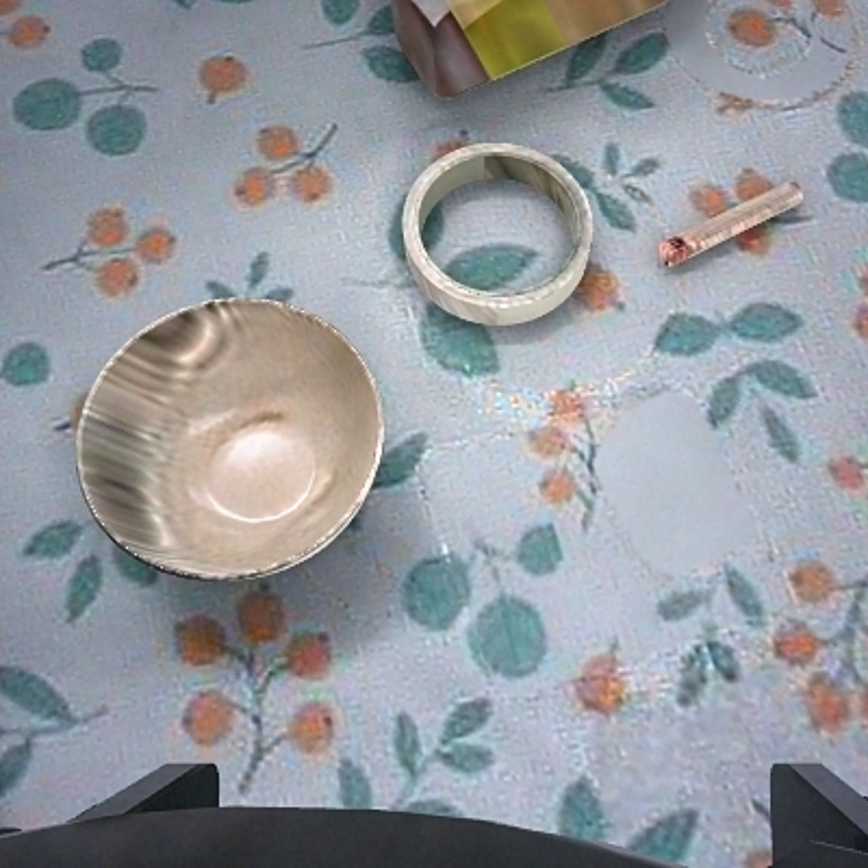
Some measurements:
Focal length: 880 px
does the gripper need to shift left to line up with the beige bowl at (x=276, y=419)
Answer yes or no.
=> yes
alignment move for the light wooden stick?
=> right 0.091 m, up 0.197 m
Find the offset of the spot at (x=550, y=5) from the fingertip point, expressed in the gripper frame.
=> right 0.013 m, up 0.311 m, forward 0.267 m
